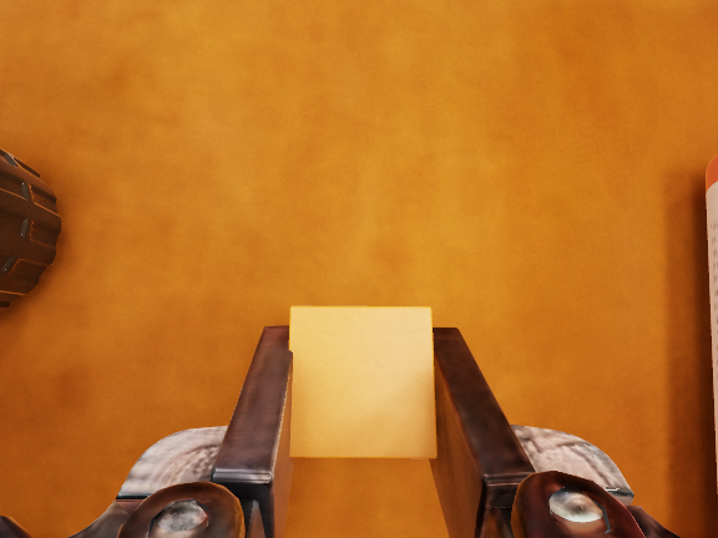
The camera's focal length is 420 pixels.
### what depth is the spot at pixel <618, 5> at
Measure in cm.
The spot at pixel <618, 5> has a depth from the camera of 17.4 centimetres.

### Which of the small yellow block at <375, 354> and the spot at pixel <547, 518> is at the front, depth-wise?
Out of the small yellow block at <375, 354> and the spot at pixel <547, 518>, closest to the camera is the spot at pixel <547, 518>.

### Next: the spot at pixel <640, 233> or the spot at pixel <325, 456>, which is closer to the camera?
Between the spot at pixel <325, 456> and the spot at pixel <640, 233>, the nearer to the camera turns out to be the spot at pixel <325, 456>.

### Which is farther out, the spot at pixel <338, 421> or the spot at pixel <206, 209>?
Of the spot at pixel <338, 421> and the spot at pixel <206, 209>, the more distant from the viewpoint is the spot at pixel <206, 209>.

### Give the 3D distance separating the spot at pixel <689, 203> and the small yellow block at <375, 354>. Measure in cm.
The distance of the spot at pixel <689, 203> from the small yellow block at <375, 354> is about 15.3 centimetres.

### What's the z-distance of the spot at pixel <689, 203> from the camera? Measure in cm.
Looking through the camera, the spot at pixel <689, 203> is about 16.0 centimetres away.

